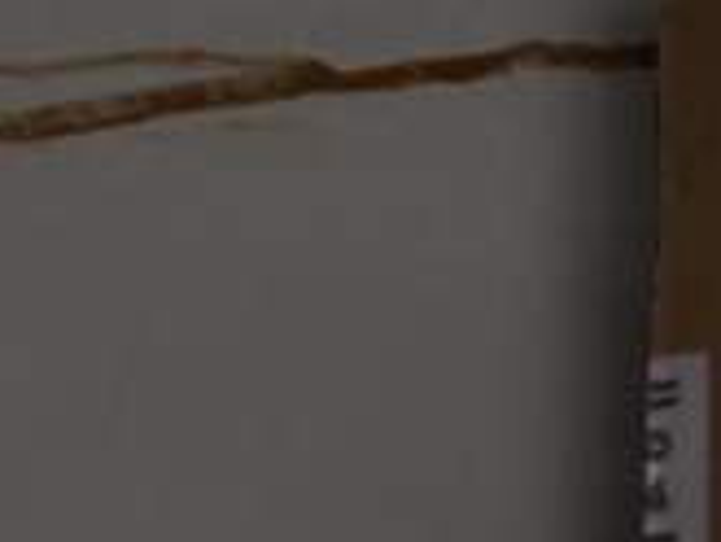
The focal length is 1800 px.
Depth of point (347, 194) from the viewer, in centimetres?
About 23.0 cm from the camera.
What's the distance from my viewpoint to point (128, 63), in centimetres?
Estimated at 23.5 cm.
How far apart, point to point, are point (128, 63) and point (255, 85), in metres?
Straight line: 0.017 m.
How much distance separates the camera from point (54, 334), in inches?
I'd estimate 8.4 in.
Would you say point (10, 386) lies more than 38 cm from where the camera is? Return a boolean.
false
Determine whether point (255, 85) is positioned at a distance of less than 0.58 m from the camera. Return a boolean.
true
